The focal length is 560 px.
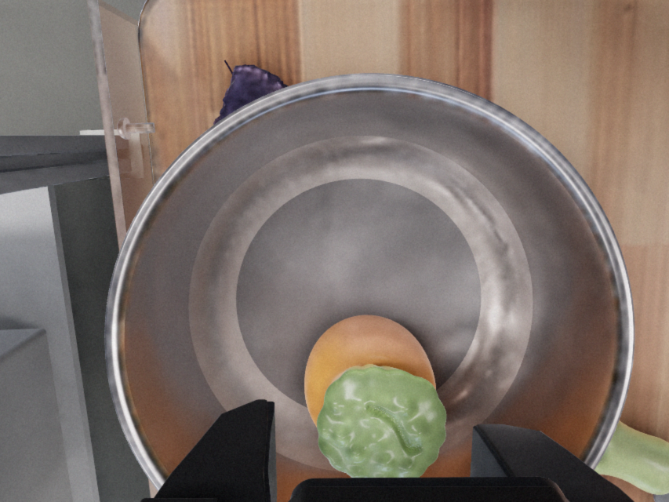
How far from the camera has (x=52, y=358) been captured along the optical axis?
545 mm

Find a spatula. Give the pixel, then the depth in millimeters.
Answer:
(659, 461), 181 millimeters

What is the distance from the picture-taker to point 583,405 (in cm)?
13.6

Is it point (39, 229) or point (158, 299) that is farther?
point (39, 229)

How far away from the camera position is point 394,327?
0.528ft

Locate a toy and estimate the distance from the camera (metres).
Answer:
[384, 419], 0.130 metres

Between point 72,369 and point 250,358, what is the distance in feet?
1.469

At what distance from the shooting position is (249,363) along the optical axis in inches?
6.85

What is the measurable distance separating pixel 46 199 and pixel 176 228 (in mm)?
443

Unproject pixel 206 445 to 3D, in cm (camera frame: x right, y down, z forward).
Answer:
(-2.4, 3.7, 10.6)

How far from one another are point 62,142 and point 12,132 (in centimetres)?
29.3

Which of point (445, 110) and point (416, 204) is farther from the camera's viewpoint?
point (416, 204)

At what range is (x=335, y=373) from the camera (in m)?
0.147

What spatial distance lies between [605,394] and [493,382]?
0.143ft

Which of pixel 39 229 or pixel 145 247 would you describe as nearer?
pixel 145 247

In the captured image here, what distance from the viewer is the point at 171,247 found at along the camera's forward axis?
5.44 inches

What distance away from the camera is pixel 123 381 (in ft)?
0.412

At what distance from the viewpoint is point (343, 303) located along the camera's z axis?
0.171m

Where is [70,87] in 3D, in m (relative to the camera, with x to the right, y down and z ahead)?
(-0.322, -0.200, 0.678)
